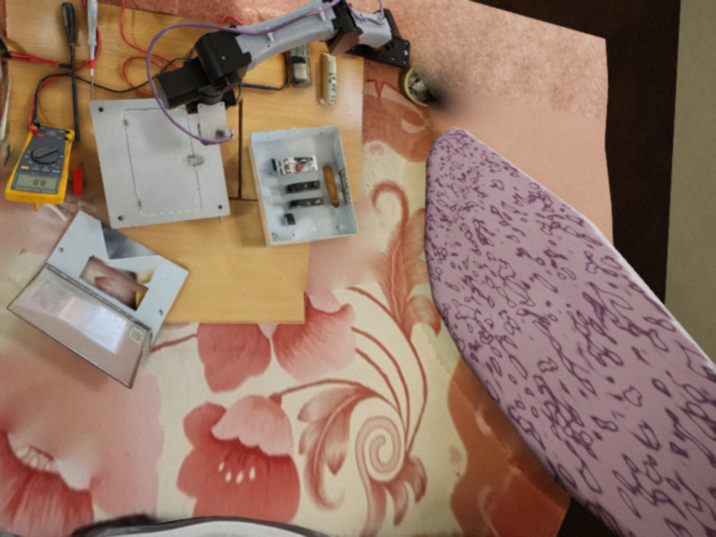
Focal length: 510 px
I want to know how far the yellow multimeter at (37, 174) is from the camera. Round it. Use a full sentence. The camera is separated from the yellow multimeter at (37, 174) by 3 feet.
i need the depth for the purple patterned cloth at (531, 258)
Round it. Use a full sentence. From the lens, the purple patterned cloth at (531, 258) is about 5 feet away.
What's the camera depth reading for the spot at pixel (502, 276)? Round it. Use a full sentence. In camera coordinates, the spot at pixel (502, 276) has a depth of 4 feet.
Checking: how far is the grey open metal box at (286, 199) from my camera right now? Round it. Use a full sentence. Seen from the camera, the grey open metal box at (286, 199) lies at a depth of 4 feet.
